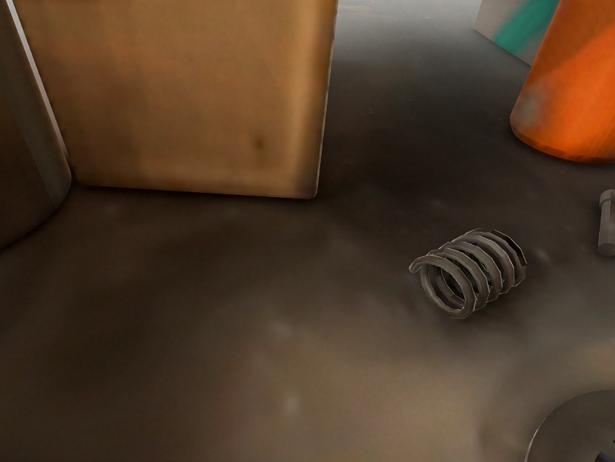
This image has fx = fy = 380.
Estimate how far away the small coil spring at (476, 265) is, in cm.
11.2
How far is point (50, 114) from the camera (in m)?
0.22
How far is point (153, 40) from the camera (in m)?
0.12
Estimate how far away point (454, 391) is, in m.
0.10
